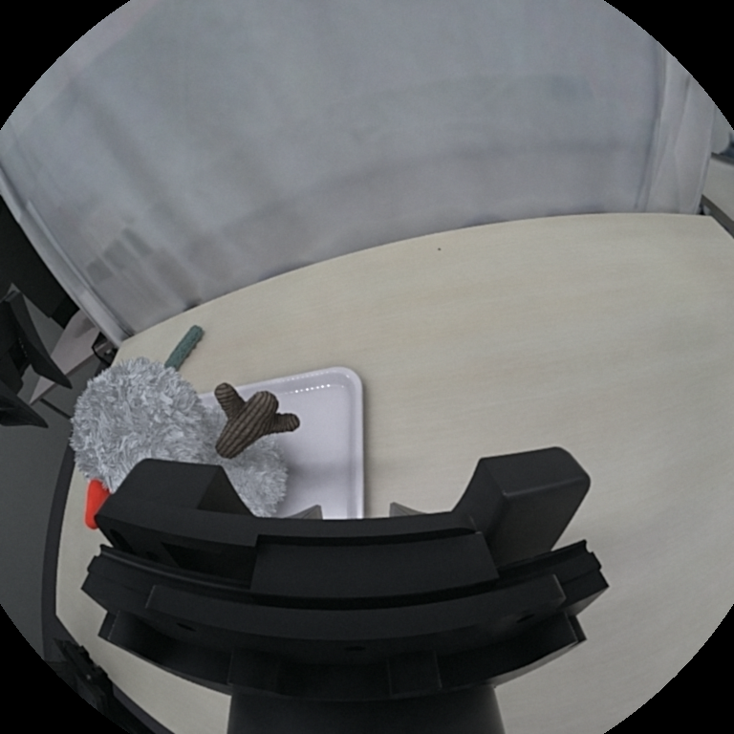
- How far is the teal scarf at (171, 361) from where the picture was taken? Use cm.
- Around 41.6 centimeters.
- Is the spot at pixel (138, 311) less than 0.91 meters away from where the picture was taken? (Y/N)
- Y
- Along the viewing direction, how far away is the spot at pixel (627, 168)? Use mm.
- 286 millimeters.
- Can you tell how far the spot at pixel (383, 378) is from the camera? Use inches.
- 11.6 inches or so.
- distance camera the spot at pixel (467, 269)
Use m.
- That's 0.343 meters.
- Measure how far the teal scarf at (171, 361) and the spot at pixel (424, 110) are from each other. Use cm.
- approx 52.2 centimeters
